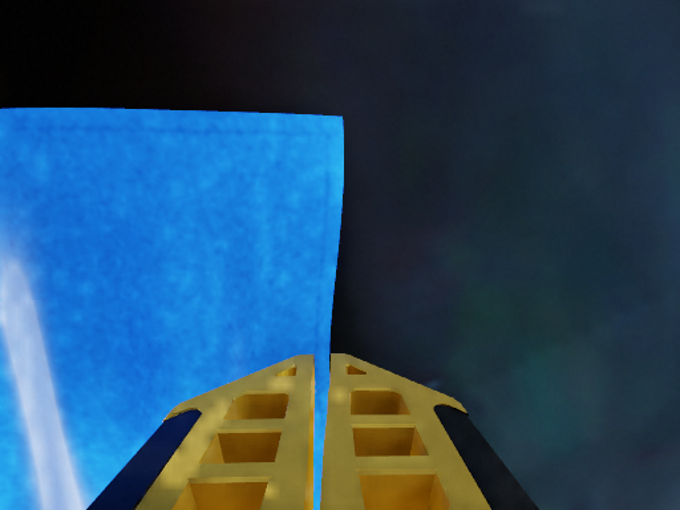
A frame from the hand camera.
- How far from point (x=425, y=28) is point (x=494, y=396), in cm? Format: JSON
- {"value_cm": 11.3}
- Tell me how far into the scene point (x=425, y=28) sits, measured from the camera. Answer in cm. Format: JSON
- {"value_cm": 9.4}
- Give the depth of point (x=108, y=109) relative to the camera. Answer in cm. Format: JSON
- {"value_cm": 9.1}
- What distance separates point (x=387, y=170) from the camera, in cm? Format: JSON
- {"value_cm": 9.9}
- Estimate the real-world distance between point (x=593, y=234) and point (x=357, y=197). Answer in cm. Format: JSON
- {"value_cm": 7.2}
- Depth to point (x=160, y=71), please. Answer in cm. Format: JSON
- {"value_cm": 9.2}
- Find the real distance, not the image one, between point (x=160, y=71) and point (x=387, y=170). Answer in cm. Format: JSON
- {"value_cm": 6.8}
